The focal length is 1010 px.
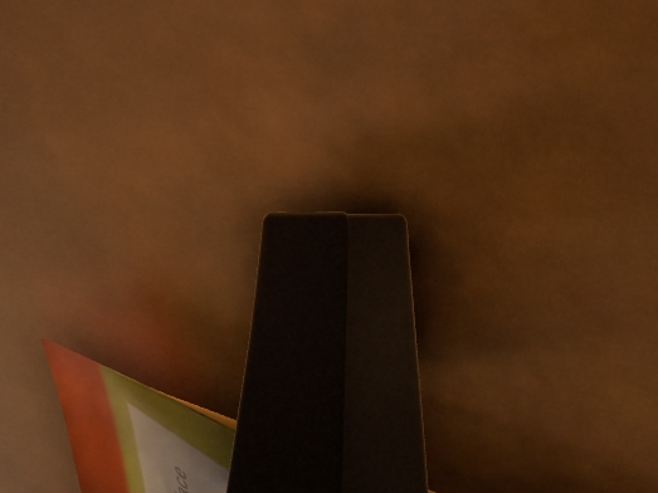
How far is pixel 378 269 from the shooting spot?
0.076m

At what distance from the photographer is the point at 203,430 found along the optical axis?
104mm

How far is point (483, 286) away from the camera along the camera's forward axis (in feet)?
0.278

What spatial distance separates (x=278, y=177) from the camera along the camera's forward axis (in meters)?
0.089

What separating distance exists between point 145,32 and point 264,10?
0.043ft

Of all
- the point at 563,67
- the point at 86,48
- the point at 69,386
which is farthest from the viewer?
the point at 69,386

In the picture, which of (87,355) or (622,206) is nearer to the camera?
(622,206)

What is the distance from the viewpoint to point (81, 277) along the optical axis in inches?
4.49

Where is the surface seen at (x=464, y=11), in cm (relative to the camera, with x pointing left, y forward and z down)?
(-0.9, 6.9, -1.6)

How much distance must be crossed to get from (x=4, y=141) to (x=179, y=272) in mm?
22

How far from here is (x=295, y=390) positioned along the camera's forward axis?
67 mm

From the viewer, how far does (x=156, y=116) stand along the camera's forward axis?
0.091 metres

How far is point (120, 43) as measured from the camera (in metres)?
0.087

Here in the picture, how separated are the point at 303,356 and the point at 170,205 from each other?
3.4 cm

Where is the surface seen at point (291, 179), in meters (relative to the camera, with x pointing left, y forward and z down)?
(0.003, 0.088, -0.006)

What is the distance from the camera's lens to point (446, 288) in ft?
0.286

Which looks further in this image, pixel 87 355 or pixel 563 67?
pixel 87 355

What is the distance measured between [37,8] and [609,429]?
0.206ft

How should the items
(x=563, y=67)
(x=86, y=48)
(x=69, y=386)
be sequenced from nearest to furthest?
(x=563, y=67)
(x=86, y=48)
(x=69, y=386)

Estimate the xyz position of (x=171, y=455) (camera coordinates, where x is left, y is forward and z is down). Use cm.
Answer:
(1.7, 11.0, 2.3)

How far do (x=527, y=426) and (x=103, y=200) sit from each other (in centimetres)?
4.8
